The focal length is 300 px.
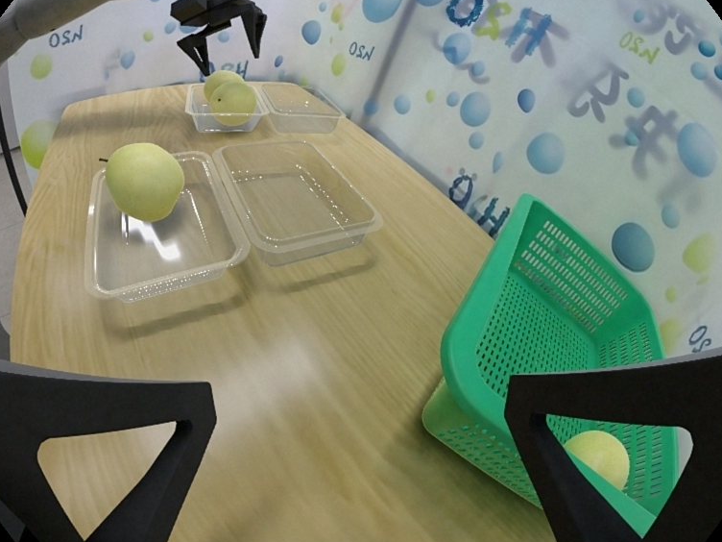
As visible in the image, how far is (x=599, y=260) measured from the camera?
0.319 m

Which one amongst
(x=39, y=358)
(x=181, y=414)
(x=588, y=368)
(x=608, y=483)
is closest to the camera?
(x=181, y=414)

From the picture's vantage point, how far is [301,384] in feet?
0.678

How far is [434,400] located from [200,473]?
6.30 inches

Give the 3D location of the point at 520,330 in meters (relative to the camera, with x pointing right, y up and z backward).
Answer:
(0.186, -0.069, -0.315)

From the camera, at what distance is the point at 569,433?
0.764 feet

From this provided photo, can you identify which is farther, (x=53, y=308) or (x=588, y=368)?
(x=588, y=368)

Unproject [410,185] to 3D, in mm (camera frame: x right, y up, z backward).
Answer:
(80, 137, -473)

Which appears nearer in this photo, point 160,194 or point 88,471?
point 88,471

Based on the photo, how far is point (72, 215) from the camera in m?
0.218

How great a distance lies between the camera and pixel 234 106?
1.249 ft

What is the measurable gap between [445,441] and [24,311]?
36.4 cm

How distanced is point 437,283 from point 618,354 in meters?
0.275

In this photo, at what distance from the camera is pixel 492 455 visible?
16.1 centimetres

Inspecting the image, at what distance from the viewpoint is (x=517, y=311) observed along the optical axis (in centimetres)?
33.5

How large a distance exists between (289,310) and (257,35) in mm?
414

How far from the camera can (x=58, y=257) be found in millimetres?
185
